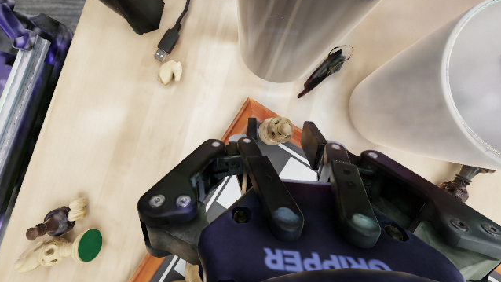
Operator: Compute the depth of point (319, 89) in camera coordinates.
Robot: 9.0 in.
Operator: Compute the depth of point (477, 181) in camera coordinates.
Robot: 8.3 in.
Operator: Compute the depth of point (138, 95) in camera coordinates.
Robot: 9.4 in.
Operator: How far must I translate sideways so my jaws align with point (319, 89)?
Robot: From here, 2.2 in to the right.
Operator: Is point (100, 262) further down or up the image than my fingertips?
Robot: In the image, point (100, 262) appears further down.
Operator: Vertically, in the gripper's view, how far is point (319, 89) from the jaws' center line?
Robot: Shift 0.5 in up to line up.
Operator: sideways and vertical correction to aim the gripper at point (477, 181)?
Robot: Needs 8.6 in to the right and 2.8 in down to point at point (477, 181).
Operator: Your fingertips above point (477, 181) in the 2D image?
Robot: Yes.
